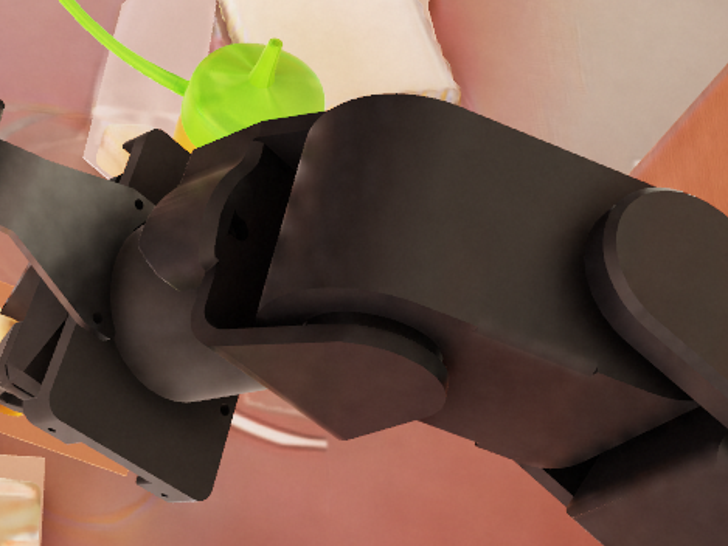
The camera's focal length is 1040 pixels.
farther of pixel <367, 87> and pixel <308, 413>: pixel <367, 87>
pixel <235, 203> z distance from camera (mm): 271
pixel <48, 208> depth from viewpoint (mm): 279
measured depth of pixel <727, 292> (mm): 249
